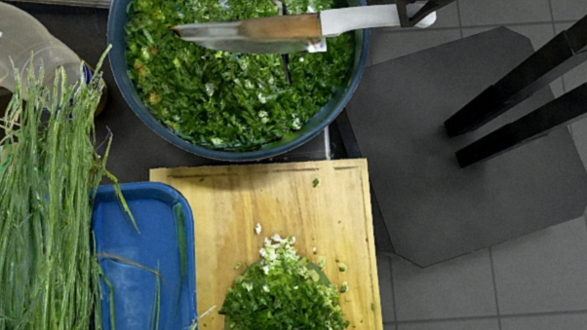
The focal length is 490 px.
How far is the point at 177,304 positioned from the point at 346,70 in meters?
0.409

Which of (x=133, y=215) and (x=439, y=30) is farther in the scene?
(x=439, y=30)

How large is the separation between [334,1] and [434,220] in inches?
32.70

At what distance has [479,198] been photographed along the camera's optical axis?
140.3cm

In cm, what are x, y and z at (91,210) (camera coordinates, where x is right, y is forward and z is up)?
(-20.8, 50.1, -4.7)

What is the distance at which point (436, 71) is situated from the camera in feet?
4.798

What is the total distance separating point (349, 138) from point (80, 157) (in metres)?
1.087

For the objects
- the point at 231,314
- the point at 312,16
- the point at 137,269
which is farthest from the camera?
the point at 231,314

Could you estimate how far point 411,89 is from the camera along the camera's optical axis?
4.768ft

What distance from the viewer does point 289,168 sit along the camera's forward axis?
768 millimetres

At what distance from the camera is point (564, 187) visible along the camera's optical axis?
140.9 cm

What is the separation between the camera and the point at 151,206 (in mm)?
524

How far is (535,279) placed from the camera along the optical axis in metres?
1.601

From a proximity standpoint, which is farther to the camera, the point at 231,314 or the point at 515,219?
the point at 515,219

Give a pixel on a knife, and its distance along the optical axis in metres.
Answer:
[273,39], 0.574 metres

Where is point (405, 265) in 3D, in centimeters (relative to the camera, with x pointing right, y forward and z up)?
(36.4, 160.6, -32.7)

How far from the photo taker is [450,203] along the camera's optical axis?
1400mm

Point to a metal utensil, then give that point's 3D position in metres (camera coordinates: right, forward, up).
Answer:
(282,5), at (-0.016, 0.670, 0.221)

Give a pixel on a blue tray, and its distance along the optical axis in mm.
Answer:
[161, 232], 520 mm

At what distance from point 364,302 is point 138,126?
0.456 m
